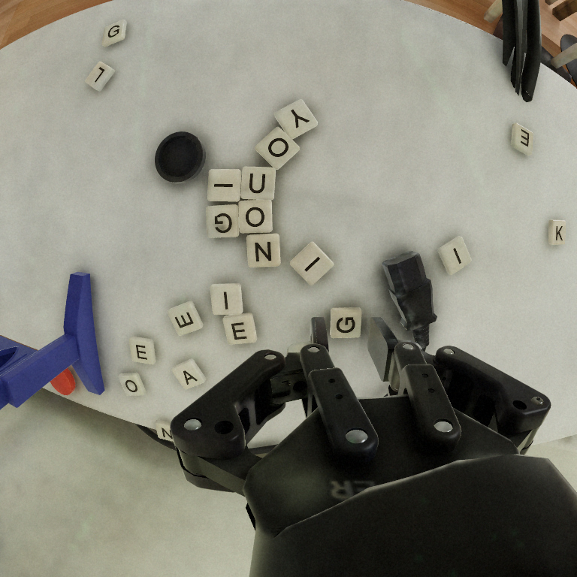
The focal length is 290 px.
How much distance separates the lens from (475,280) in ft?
0.560

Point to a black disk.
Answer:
[173, 167]

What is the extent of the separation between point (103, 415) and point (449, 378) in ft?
1.151

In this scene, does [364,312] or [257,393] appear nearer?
[257,393]

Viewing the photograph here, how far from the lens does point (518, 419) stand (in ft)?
0.228

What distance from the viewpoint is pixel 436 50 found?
0.132 metres

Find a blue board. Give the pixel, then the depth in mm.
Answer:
[28,365], 121 mm

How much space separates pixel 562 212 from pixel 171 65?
303 millimetres

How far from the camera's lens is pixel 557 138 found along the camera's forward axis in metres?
0.139

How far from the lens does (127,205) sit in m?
0.166

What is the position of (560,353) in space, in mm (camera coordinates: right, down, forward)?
(251, 60, 183)

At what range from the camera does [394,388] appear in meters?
0.125

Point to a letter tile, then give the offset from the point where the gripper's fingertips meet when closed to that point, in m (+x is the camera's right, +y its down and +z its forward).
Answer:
(185, 375), offset (-0.105, 0.033, 0.021)

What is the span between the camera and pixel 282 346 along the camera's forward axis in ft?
0.613

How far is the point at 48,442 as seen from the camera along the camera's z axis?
206mm

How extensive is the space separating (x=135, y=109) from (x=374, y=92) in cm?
15.2

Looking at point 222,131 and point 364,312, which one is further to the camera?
point 364,312

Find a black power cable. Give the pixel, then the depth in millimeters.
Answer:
[419,310], 159 millimeters

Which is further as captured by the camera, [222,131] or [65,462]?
[65,462]

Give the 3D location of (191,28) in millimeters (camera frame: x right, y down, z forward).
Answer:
(-65, -173, 134)

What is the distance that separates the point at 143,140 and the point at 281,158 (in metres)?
0.092
